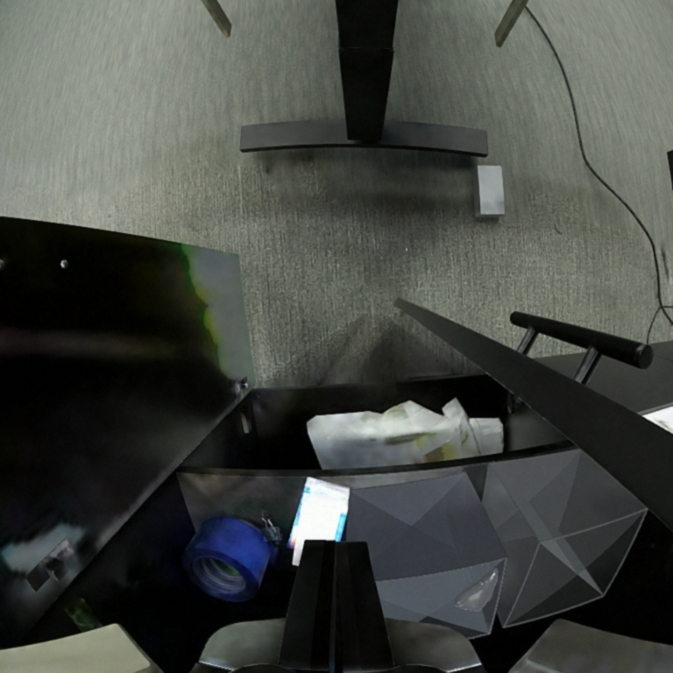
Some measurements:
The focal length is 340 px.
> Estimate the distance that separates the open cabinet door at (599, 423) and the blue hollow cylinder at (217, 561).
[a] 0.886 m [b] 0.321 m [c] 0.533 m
c
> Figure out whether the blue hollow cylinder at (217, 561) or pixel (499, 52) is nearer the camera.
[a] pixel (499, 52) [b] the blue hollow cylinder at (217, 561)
b
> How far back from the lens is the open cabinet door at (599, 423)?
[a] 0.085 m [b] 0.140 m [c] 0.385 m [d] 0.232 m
a
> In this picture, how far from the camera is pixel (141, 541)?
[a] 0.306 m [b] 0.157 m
a
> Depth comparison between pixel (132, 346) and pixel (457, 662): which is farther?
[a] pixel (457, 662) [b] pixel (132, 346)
b
